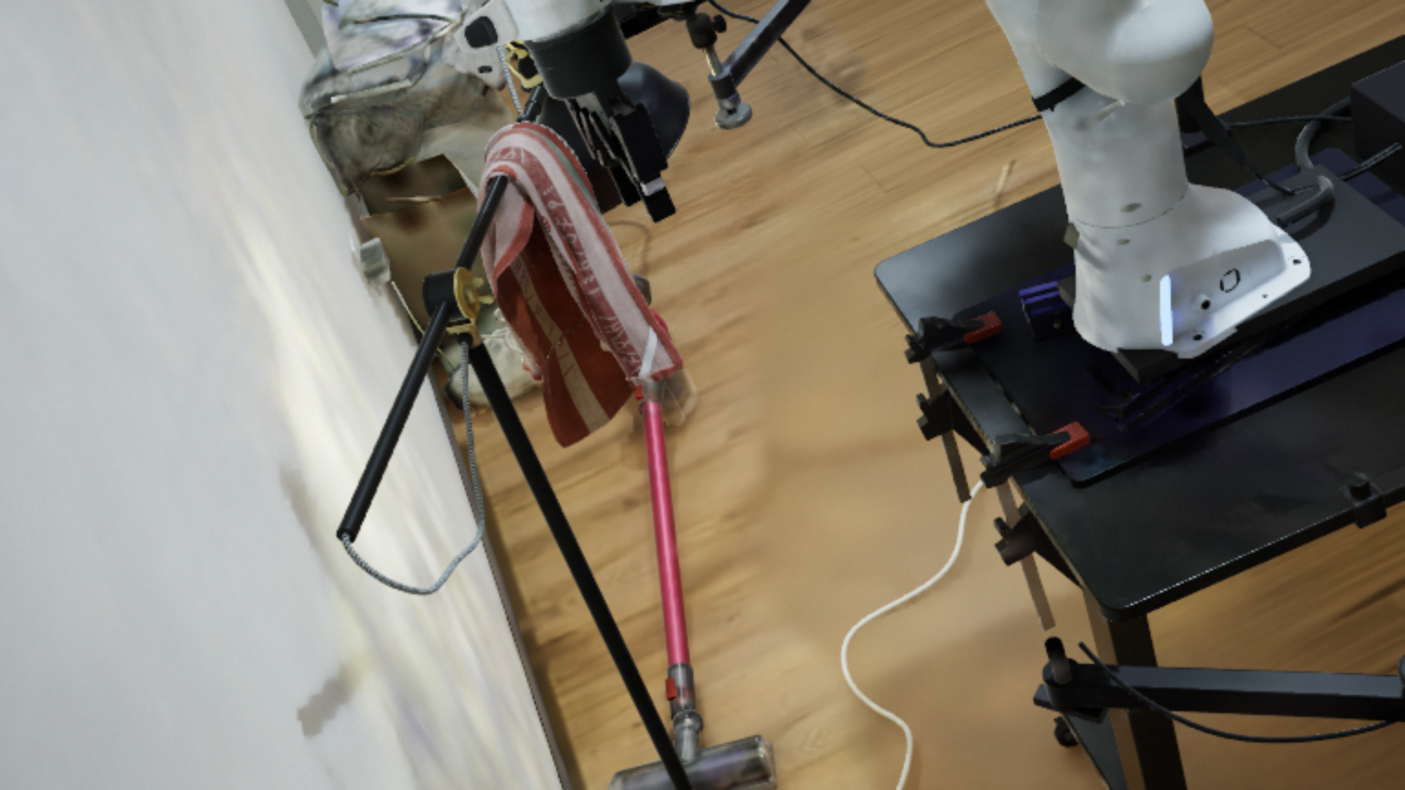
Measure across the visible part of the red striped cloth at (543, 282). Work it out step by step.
True size: about 14.4 cm
Edge pixels: (497, 306), (616, 245)
Apparent size = sqrt((616 - 497)^2 + (306 - 245)^2) = 134 px
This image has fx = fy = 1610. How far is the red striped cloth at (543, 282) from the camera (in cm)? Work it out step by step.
Depth = focal length * true size / apparent size = 1610 * 14.4 / 134 = 173.0 cm
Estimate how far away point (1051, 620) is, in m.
1.646
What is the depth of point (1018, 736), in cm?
235.8
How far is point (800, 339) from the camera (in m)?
3.241
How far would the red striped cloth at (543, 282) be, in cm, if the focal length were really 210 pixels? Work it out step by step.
Depth = focal length * true size / apparent size = 210 * 14.4 / 134 = 22.6 cm
